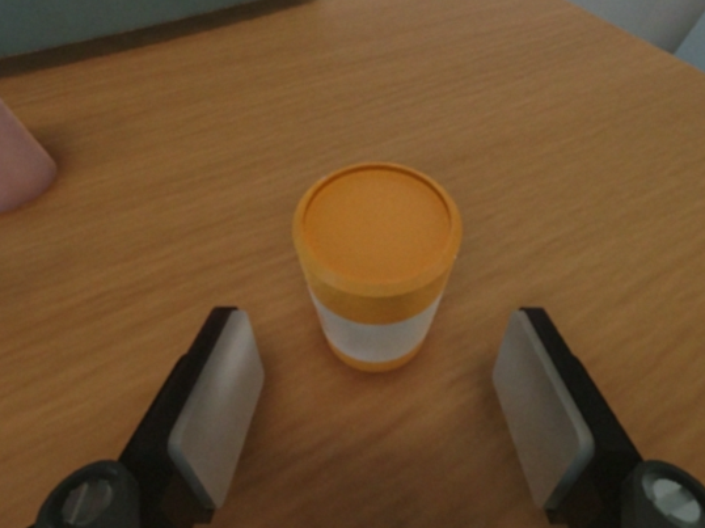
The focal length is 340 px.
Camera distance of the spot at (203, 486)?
2.8 in
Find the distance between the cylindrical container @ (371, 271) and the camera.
3.0 in
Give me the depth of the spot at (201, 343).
3.1 in
